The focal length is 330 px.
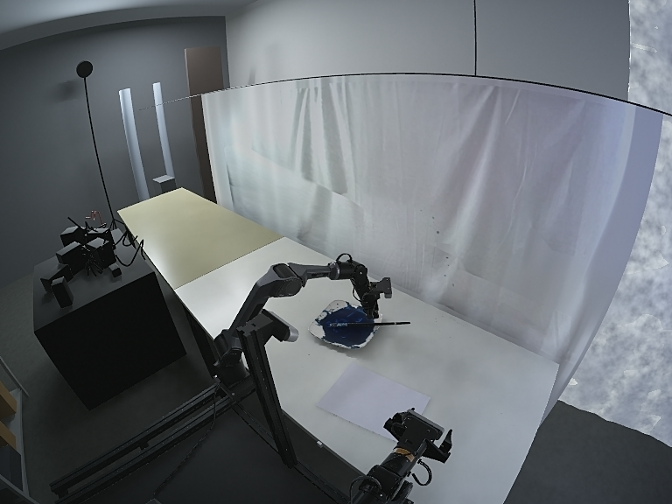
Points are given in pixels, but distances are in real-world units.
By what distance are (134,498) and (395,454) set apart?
0.744 meters

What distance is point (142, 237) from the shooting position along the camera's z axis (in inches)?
81.52

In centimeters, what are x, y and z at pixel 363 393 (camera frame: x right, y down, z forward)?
(8.6, 44.2, 95.8)

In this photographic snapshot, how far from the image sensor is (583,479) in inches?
41.90

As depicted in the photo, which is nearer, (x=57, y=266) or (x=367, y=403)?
(x=367, y=403)

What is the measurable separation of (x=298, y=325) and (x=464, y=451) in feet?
2.525

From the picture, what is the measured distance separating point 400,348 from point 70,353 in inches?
69.49

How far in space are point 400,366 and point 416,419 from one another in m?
0.490

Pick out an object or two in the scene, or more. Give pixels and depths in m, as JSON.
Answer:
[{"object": "plate", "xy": [344, 312], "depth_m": 1.302}]

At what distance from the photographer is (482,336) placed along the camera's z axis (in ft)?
3.744

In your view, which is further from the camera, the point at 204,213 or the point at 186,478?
the point at 204,213

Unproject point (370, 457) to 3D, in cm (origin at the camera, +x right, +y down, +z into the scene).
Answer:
(9.3, 55.3, 76.1)

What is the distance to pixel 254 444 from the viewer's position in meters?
0.819

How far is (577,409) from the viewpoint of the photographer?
1464 millimetres

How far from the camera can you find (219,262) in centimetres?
172.3

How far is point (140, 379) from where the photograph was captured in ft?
5.799

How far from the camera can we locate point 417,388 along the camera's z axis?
0.960 metres
